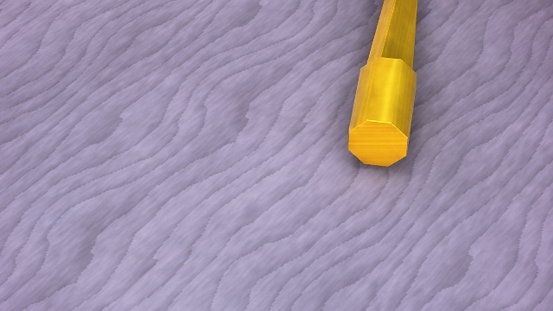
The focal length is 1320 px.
What's the distance to pixel [454, 82] from the camera position, in centimetres? Tell me briefly.
Pixel [454, 82] is at a depth of 38.5 cm.
Where along the depth axis is pixel [19, 221], counting from the camera, in centimetres? Tell me briefly.
From the lens, pixel [19, 221] is about 35.0 cm away.
Estimate how far from the lens pixel [18, 33] is. Measure in centimetres. Tell me briefly.
The range from the camera to pixel [18, 33] is 40.4 cm.
What is the distance between the camera and the yellow peg at pixel [389, 119], in centimetres? Tell me briefly.
In camera coordinates, the yellow peg at pixel [389, 119] has a depth of 34.9 cm.
From the camera's point of view, is pixel [497, 199] more than 10 cm away? Return a boolean.
True
Based on this photo, what's the distance between the yellow peg at pixel [389, 119] and pixel [18, 33], in centimetres? Tell me briefly.
The 3D distance between the yellow peg at pixel [389, 119] and pixel [18, 33] comes to 12.5 cm.
Give the depth of pixel [535, 117] relative to the camera. Measure in centimetres. Tell me briefly.
The camera is separated from pixel [535, 117] by 37.4 cm.
